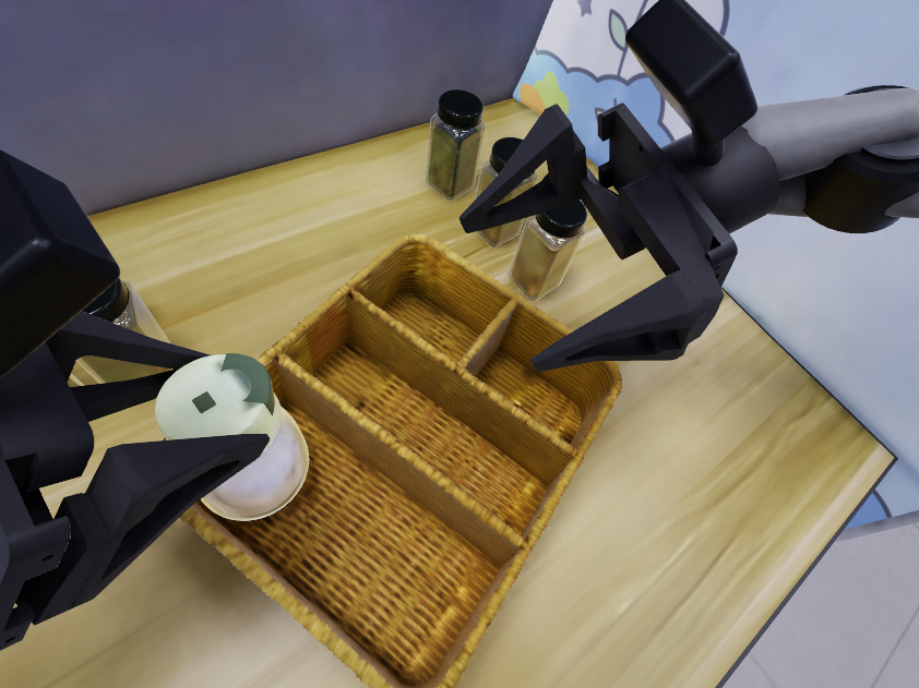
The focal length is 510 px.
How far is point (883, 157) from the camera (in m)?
0.230
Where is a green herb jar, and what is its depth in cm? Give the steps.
Location: (453, 182)
Edge pixels: (427, 155), (478, 162)
Size in pixels = sqrt((478 - 427)^2 + (162 - 155)^2) = 51 px
Physical size ≈ 5.3 cm
Depth = focal length * physical size / size in pixels = 510 * 5.3 / 51 = 53.0 cm
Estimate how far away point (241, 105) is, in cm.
47.1
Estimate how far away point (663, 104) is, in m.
0.543
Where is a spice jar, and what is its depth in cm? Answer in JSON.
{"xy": [552, 253], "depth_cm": 44.2}
